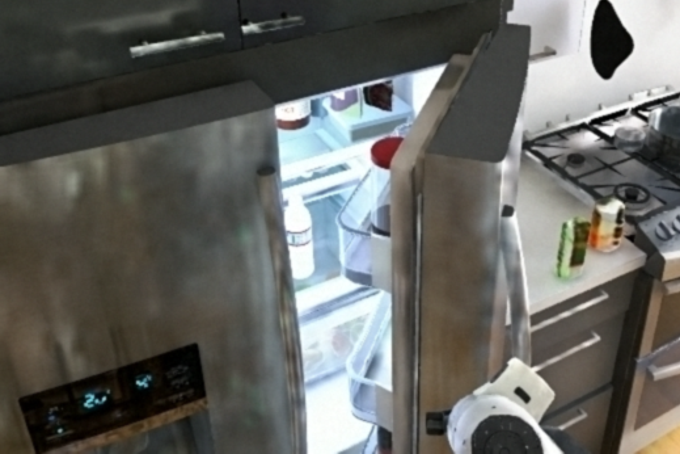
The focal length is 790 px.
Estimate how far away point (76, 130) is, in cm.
98.4
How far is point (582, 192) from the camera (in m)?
2.488
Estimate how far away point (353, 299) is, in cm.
175.1
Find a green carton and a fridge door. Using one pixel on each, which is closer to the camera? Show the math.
Green carton: pixel (575, 235), depth ≈ 202.8 cm
Fridge door: pixel (405, 371), depth ≈ 118.0 cm
Comparison: 118.0 < 202.8
Closer to the camera: fridge door
